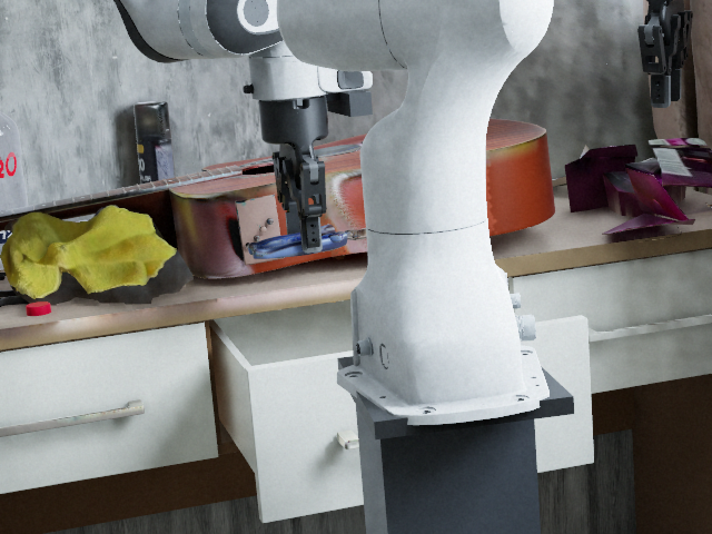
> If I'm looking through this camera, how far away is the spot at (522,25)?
roughly 118 cm
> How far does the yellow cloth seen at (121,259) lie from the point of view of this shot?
roughly 177 cm
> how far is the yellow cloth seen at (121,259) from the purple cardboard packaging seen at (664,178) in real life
roughly 75 cm
